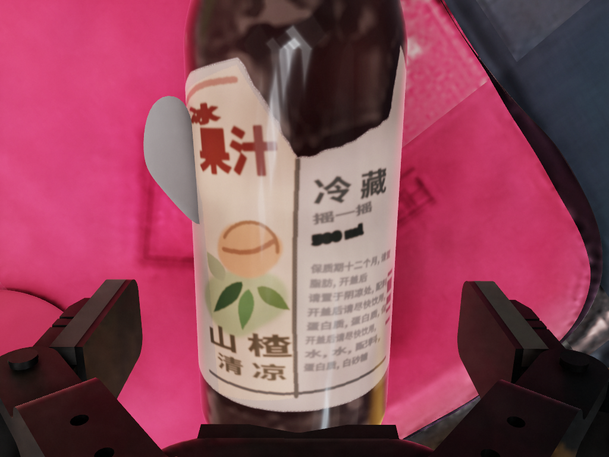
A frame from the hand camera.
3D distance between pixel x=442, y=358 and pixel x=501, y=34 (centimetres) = 13.3
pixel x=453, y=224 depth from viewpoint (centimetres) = 22.2
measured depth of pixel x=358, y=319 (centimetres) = 16.6
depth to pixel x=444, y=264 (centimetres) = 22.7
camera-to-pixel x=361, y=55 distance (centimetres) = 14.2
